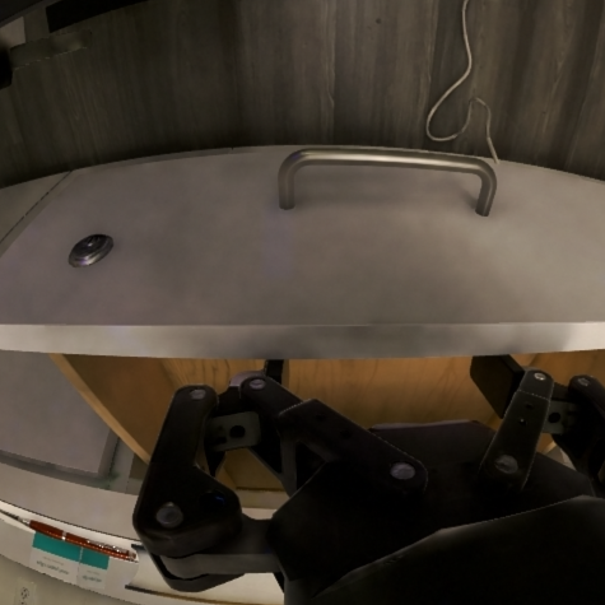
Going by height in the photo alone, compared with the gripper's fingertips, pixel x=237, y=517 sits lower.
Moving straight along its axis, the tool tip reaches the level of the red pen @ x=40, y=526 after 0.2 inches.
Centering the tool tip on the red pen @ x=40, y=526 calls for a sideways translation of 12.5 inches to the left.
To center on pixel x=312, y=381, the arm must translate left.
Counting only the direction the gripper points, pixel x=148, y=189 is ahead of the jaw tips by 2.1 inches.
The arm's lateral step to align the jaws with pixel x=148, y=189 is 5.2 inches to the left.
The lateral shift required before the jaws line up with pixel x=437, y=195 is 1.4 inches to the right.
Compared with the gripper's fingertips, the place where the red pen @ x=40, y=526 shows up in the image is lower.
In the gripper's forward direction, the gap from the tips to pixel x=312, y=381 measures 5.1 inches.
